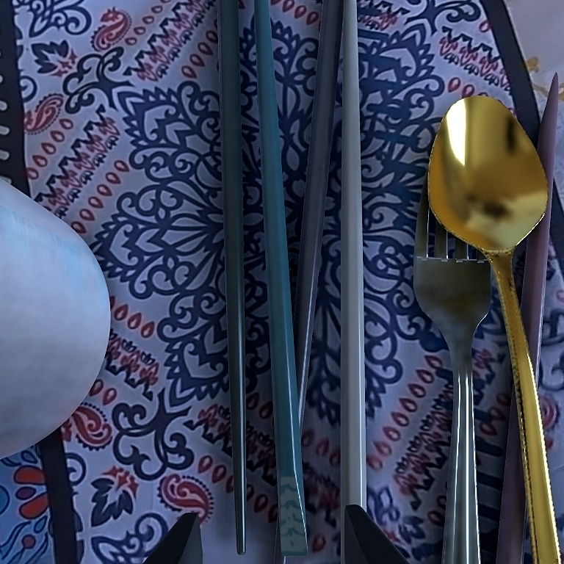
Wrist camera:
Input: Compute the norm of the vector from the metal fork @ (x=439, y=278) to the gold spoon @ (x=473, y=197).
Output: ~2.8 centimeters
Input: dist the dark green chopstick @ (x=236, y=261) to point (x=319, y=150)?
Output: ~4.7 centimeters
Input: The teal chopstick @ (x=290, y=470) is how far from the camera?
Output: ~14.0 centimeters
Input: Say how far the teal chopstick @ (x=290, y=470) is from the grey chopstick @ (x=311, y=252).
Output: ~6.7 centimeters
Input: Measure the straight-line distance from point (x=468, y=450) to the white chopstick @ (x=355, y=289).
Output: ~5.7 centimeters
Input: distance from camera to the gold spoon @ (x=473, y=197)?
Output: ~15.3 centimeters
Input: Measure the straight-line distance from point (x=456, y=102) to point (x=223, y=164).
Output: ~7.5 centimeters
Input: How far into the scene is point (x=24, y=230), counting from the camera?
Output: ~11.3 centimeters
